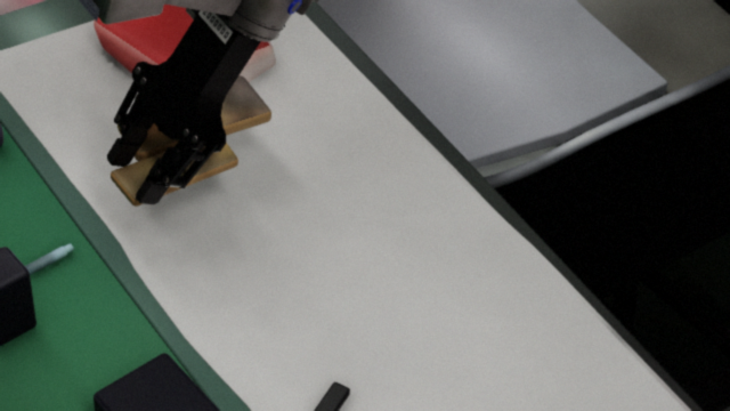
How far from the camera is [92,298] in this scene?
1349mm

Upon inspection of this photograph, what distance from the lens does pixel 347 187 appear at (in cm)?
143.4

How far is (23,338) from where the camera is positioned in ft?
4.331

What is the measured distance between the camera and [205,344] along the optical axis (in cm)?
132.1

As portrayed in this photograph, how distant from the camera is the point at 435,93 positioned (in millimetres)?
1630

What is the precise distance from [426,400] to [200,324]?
176 millimetres

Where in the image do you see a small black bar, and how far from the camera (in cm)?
[330, 401], 128.5 cm

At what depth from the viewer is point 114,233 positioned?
138.7cm

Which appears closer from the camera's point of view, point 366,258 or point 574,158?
point 366,258

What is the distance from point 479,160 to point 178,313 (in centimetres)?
36.2

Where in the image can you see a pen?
(57, 252)

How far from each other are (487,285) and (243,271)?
18.5cm

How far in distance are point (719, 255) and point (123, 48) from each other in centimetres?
113.3

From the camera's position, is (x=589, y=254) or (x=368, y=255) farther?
(x=589, y=254)

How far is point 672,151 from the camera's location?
168.6 cm

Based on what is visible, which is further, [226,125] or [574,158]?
[574,158]

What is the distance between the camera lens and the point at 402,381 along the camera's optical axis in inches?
51.53

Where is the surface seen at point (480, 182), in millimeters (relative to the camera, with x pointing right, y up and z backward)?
(93, 19, -1449)

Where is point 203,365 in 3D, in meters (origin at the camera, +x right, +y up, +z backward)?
(-0.117, -0.116, -1.310)
